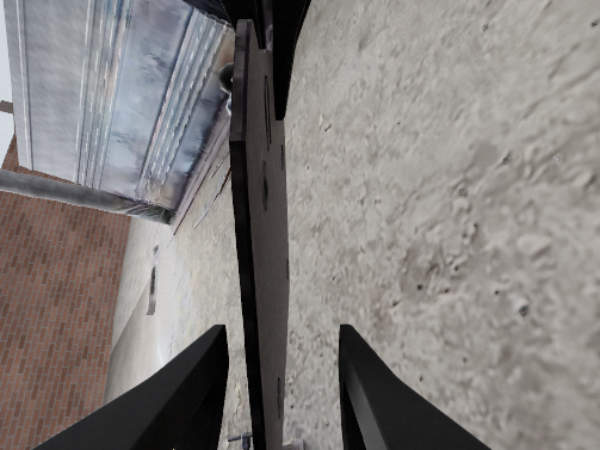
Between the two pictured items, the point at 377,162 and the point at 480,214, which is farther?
the point at 377,162

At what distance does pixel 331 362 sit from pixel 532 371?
1.787 ft

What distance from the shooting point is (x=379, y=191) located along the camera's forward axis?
0.988 metres

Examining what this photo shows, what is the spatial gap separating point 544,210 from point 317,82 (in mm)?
984

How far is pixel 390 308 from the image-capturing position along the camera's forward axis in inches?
34.60

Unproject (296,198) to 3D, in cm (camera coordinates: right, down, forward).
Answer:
(-1.1, -8.7, 141.6)

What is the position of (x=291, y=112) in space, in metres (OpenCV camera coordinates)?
(-0.030, -0.421, 1.599)

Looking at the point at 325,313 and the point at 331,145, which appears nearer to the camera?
the point at 325,313

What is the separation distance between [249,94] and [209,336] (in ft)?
0.184

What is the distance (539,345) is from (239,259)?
24.33 inches

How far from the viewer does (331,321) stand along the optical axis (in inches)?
42.58

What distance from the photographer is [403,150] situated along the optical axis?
93.3 cm

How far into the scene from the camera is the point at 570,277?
1.822ft

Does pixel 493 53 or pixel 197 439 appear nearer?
pixel 197 439

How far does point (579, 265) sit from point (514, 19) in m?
0.438

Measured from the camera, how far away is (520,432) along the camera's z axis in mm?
581

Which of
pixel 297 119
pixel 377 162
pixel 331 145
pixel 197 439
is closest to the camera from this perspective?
pixel 197 439

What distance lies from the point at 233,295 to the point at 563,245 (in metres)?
1.449

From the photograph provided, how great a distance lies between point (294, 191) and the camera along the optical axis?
1.445 m

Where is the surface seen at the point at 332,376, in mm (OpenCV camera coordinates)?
(79, 367, 1032)

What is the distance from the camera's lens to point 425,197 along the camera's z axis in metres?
0.842

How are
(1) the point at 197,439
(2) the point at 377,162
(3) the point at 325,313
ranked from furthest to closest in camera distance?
(3) the point at 325,313 > (2) the point at 377,162 > (1) the point at 197,439

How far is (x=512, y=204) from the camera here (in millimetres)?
657
